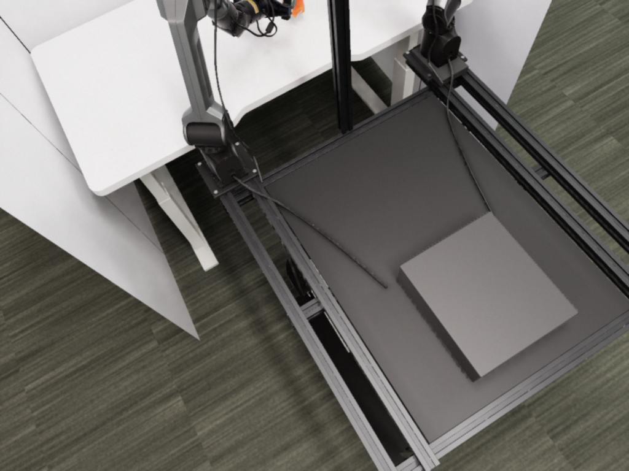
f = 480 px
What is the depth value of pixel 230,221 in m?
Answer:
approx. 1.98 m
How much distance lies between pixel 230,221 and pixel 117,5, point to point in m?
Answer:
approx. 0.86 m
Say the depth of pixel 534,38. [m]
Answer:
approx. 1.34 m
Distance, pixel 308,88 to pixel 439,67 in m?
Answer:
approx. 1.13 m
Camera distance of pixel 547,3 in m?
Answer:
approx. 1.24 m
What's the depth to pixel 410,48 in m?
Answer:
approx. 1.61 m
